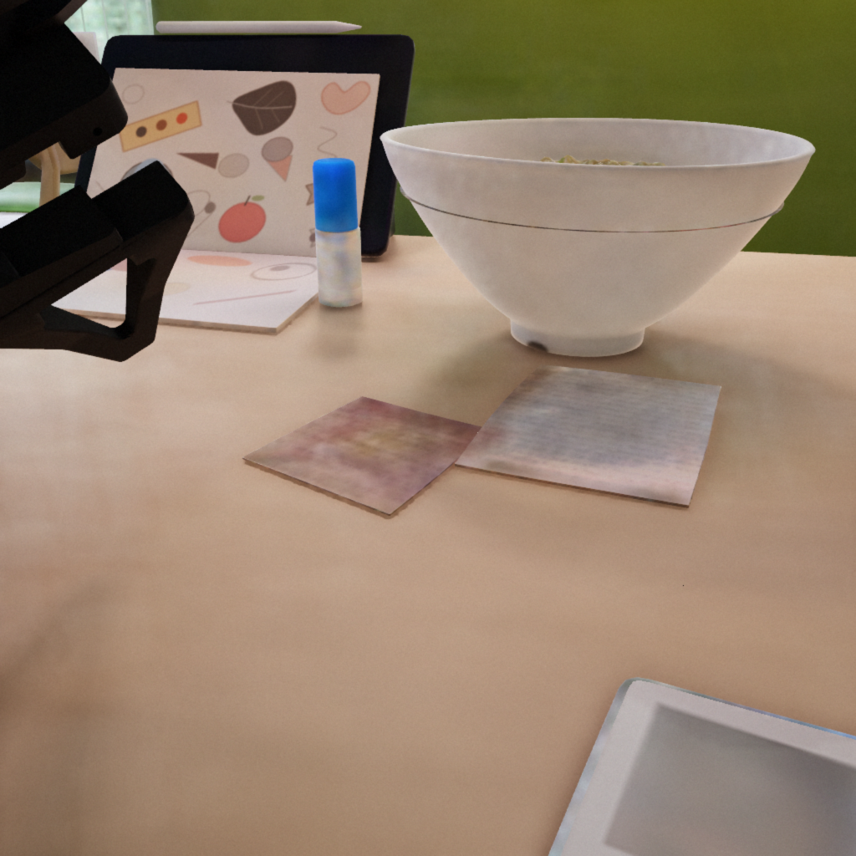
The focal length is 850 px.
Of the two, the pinkish brown paper slip at (348, 453) and the white stylus at (223, 24), the one nearest the camera is the pinkish brown paper slip.
Of the two, the small grey-white paper slip at (550, 425) and the black tablet at (378, 221), the one nearest the camera is the small grey-white paper slip.
Of the two, the white bowl at (609, 257) and the small white bottle at (344, 278), the one nearest the camera is the white bowl.
The physical width of the small white bottle at (344, 278) comes out to 2.7 centimetres.
